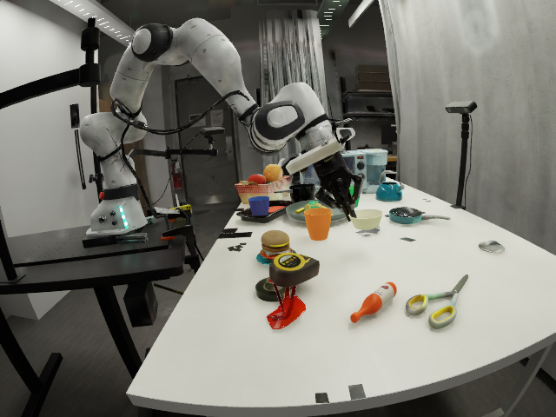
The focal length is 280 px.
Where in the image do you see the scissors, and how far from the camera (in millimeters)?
[454,298], 399 millimeters

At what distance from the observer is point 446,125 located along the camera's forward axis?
1.511 meters

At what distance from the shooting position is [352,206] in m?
0.642

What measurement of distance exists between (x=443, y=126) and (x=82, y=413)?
2.618 meters

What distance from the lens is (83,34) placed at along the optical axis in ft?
1.025

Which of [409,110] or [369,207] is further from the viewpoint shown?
[409,110]

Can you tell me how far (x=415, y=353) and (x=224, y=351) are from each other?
0.273 metres

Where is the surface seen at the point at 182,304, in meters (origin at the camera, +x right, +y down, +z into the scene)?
(-0.186, 0.186, 0.497)

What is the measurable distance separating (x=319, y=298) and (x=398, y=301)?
145 mm

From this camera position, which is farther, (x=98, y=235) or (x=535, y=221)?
(x=535, y=221)

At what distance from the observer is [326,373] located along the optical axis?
309 millimetres

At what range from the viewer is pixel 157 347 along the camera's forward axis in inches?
14.64

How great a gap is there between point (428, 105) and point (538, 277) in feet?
5.262

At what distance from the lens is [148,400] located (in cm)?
27.2

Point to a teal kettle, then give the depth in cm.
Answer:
(395, 192), 111.5 cm

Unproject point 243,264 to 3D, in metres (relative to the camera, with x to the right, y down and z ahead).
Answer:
(-0.083, 0.136, 0.663)

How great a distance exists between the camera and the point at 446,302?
16.13 inches

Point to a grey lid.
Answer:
[490,244]

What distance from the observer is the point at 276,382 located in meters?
0.303

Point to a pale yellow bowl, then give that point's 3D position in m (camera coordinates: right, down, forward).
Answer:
(370, 215), at (0.231, 0.018, 0.668)
